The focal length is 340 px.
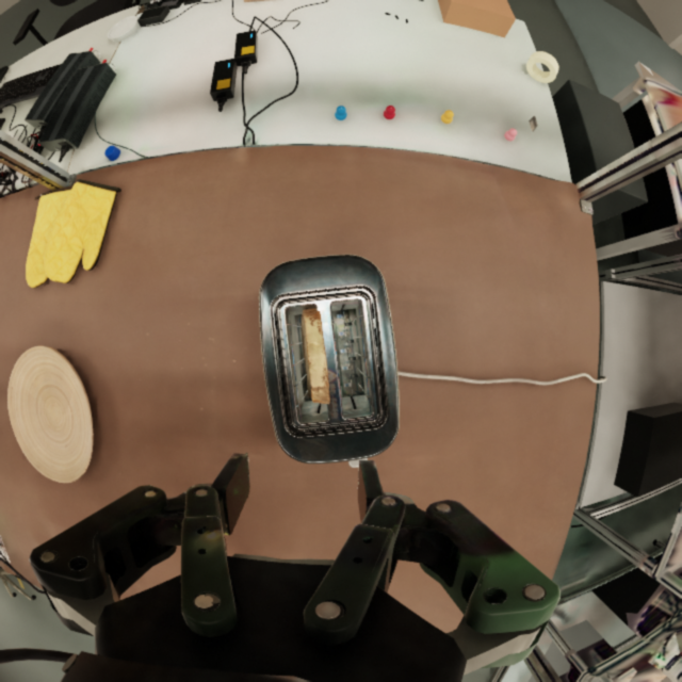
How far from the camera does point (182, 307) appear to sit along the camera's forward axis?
559mm

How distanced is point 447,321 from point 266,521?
1.644 ft

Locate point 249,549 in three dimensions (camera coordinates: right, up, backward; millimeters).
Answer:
(-182, -417, -568)

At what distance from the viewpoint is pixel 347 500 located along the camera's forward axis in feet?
1.877

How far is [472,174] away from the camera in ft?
1.868

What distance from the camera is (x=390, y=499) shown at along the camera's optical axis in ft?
0.352

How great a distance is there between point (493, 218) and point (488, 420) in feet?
1.260

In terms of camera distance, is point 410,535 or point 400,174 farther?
point 400,174

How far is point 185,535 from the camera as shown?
74mm

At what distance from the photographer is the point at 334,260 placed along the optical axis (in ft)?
1.272

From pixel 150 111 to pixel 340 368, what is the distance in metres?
0.718

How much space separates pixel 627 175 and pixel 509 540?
78.6cm

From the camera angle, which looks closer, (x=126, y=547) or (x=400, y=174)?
(x=126, y=547)

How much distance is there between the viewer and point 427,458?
1.888 ft

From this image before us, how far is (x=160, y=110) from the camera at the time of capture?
560mm

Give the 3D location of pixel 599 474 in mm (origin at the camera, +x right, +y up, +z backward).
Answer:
(1273, -659, -1225)
